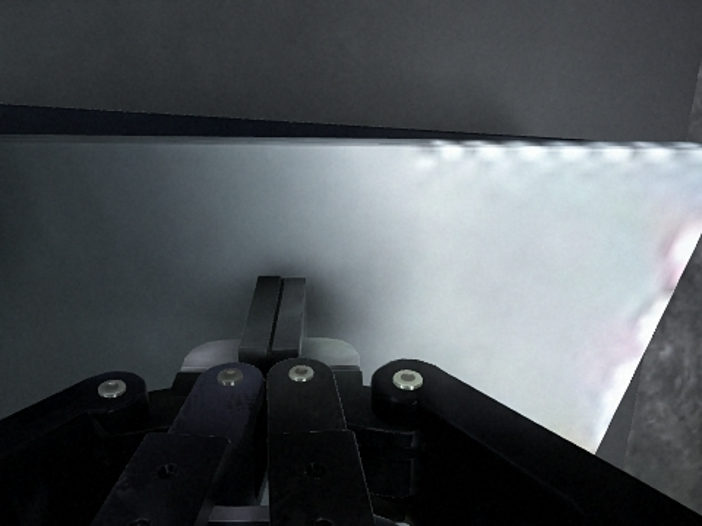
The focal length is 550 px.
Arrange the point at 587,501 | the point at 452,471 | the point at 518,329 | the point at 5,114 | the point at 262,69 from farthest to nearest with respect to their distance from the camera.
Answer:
the point at 262,69 → the point at 5,114 → the point at 518,329 → the point at 452,471 → the point at 587,501

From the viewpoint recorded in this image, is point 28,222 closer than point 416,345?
Yes

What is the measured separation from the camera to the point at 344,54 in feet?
1.15

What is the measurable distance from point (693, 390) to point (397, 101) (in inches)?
50.27

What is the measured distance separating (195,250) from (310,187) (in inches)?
1.32

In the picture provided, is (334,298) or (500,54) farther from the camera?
(500,54)

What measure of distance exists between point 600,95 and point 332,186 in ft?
0.98

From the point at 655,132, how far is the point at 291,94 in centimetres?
23.4

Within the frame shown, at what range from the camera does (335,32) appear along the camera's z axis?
0.35 m

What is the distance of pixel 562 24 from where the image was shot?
352mm

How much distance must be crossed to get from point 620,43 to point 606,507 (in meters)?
0.36

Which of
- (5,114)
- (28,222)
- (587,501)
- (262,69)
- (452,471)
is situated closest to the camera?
(587,501)

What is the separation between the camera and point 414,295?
144 millimetres

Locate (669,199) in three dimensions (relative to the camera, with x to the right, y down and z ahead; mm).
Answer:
(72, -14, 129)

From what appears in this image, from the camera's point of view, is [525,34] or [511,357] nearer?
[511,357]

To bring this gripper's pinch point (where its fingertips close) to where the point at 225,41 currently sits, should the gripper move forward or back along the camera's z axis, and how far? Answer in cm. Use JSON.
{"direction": "forward", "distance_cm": 20.2}

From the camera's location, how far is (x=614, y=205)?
0.13 metres

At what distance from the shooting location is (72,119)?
0.26m

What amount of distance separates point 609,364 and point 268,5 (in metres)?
0.29

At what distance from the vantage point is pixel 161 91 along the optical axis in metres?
0.35

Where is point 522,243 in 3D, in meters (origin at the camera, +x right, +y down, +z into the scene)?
(0.041, -0.005, 0.135)

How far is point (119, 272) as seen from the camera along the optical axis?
0.14m

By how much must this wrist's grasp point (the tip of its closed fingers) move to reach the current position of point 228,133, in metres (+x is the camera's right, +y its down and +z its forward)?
(-0.042, -0.076, 0.121)

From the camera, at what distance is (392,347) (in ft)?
0.51

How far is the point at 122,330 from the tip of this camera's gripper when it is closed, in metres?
0.05

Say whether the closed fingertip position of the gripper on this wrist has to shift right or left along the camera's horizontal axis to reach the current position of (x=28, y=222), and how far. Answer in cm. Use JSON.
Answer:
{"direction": "left", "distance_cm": 5.9}

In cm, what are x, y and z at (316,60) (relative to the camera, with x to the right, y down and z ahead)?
(-2.2, -12.8, 35.0)
